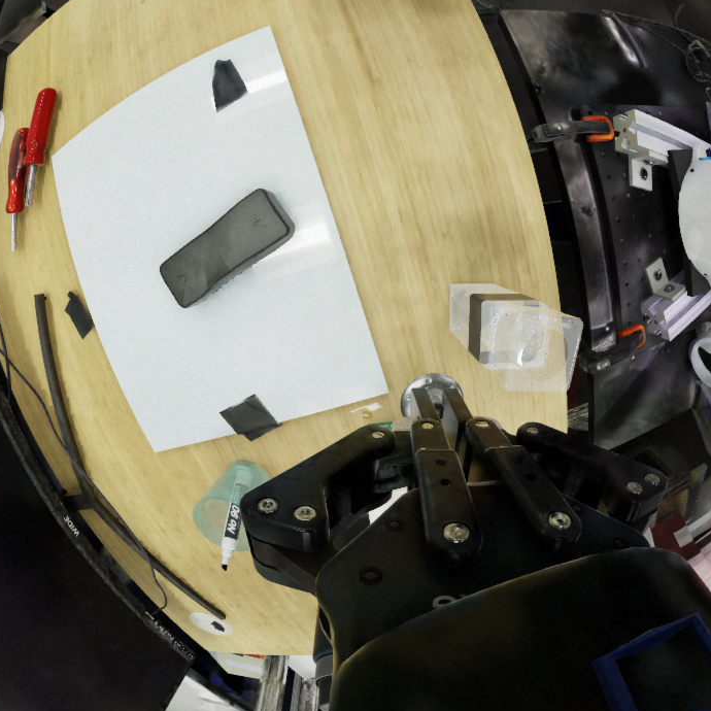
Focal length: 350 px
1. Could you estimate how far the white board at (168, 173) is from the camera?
28.4 centimeters
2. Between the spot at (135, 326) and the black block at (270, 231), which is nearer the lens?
the black block at (270, 231)
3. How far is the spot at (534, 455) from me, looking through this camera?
11.1 centimeters
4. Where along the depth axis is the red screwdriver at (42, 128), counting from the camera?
24.2 centimeters
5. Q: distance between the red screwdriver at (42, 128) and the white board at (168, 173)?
21.7 centimeters
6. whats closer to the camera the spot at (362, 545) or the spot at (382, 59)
the spot at (362, 545)
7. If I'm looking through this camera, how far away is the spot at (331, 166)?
28.7 centimeters
